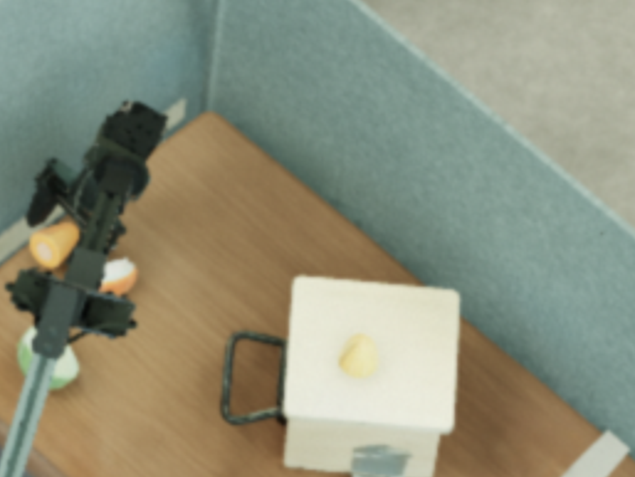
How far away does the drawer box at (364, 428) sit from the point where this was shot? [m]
approximately 4.35 m
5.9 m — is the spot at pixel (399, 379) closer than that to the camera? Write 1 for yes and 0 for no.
1
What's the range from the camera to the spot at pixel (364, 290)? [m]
approximately 4.40 m
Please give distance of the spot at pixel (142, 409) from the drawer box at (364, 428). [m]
approximately 0.21 m
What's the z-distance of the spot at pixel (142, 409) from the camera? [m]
approximately 4.43 m
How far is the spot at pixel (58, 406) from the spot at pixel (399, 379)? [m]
approximately 0.31 m
